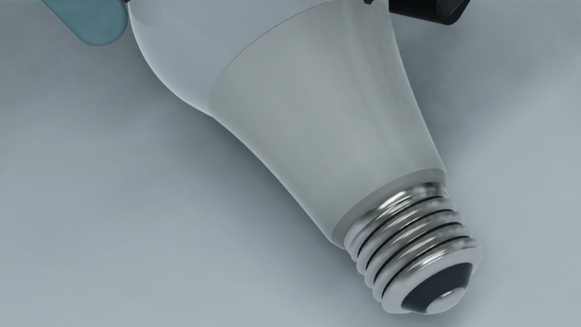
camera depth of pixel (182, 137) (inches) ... 22.3
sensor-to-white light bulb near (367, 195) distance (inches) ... 19.6
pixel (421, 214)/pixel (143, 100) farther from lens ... pixel (143, 100)
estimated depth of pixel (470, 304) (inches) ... 21.2
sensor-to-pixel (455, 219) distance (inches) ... 19.8
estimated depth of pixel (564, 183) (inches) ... 22.2
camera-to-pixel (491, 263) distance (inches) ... 21.5
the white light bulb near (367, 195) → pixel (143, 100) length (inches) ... 3.8
